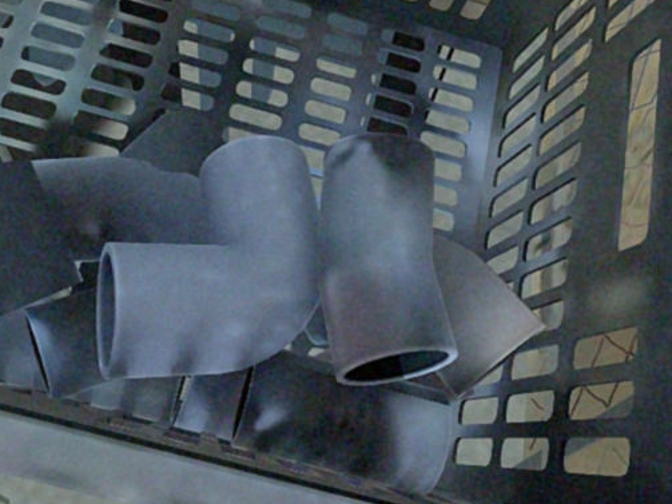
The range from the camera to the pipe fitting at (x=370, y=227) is 24.1 cm.
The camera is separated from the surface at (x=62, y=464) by 15.4 cm.
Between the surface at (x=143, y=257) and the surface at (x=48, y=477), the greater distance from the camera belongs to the surface at (x=143, y=257).
